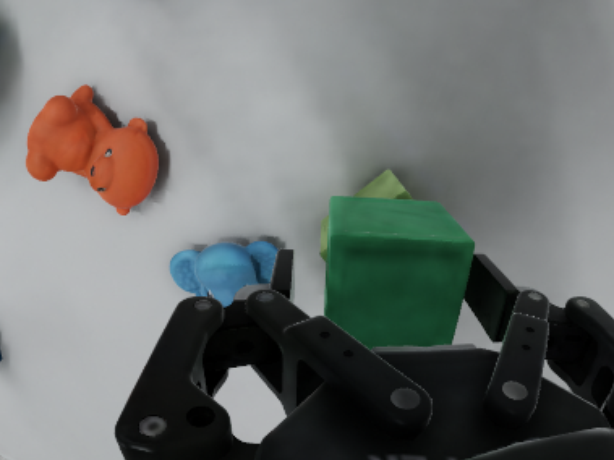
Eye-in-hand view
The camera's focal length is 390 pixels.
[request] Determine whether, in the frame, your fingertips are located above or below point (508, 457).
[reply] Above
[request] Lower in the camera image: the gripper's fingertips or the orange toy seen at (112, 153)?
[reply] The gripper's fingertips
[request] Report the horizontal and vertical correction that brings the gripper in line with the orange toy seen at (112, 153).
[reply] Left: 0.145 meters; up: 0.041 meters
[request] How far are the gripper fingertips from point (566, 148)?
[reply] Approx. 0.170 meters
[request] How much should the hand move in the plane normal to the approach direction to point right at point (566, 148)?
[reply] Right: 0.144 meters; up: 0.049 meters
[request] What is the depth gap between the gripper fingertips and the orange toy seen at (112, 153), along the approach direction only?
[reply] Approx. 0.051 meters
